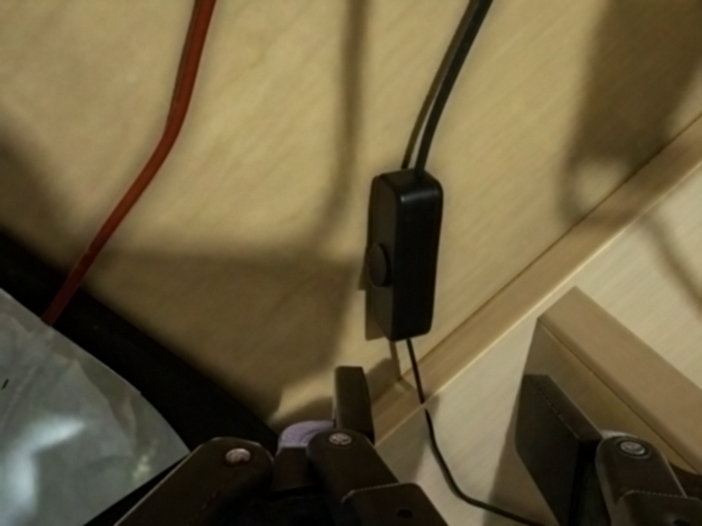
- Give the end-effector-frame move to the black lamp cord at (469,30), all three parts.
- right by 12 mm; up by 96 mm; forward by 33 mm
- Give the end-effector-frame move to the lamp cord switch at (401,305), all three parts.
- left by 5 mm; up by 13 mm; forward by 42 mm
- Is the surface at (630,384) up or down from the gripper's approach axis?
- down
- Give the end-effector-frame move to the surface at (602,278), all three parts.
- right by 76 mm; up by 13 mm; forward by 76 mm
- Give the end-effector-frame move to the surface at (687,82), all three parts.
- right by 102 mm; up by 85 mm; forward by 78 mm
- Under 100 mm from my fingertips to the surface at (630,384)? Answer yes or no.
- yes
